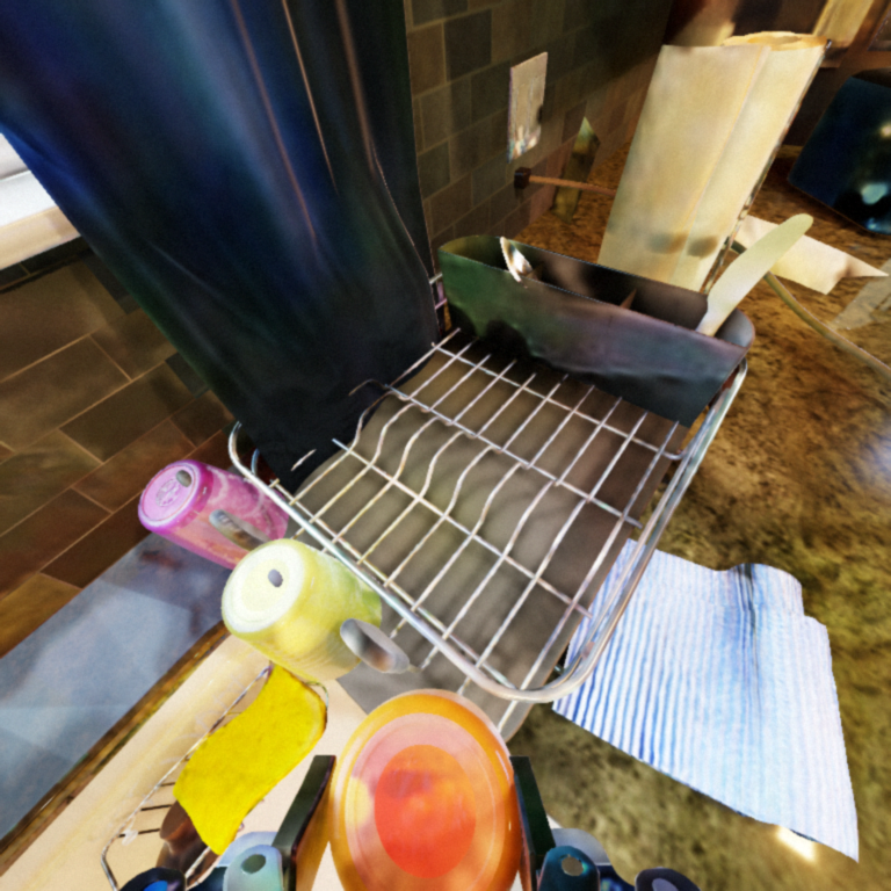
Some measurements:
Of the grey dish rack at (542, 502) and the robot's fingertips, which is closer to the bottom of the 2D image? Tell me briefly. The robot's fingertips are nearer the bottom of the 2D image than the grey dish rack at (542, 502).
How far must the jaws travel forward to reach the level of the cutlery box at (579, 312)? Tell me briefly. Estimated 19.6 cm.
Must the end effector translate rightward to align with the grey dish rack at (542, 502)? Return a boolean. true
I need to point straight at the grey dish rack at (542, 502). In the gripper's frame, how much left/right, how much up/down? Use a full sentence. The gripper should go 9.8 cm to the right and 9.1 cm up.
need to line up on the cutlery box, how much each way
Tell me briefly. I'd say 13.3 cm to the right and 26.7 cm up.
